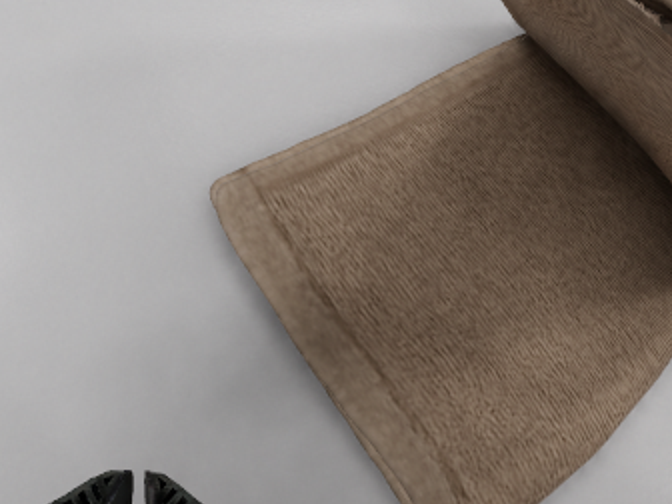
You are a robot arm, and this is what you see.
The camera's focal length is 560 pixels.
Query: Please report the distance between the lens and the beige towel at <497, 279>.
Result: ~8.3 inches
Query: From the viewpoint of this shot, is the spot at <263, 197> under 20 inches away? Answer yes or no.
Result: Yes
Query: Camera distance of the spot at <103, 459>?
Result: ~6.3 inches
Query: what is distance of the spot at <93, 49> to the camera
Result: ~8.7 inches
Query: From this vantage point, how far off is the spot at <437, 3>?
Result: ~10.9 inches
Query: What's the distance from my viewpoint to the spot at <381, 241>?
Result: ~8.1 inches
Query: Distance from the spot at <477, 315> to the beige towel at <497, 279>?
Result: ~0.7 inches
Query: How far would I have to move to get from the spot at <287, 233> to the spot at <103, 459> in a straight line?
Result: ~3.9 inches
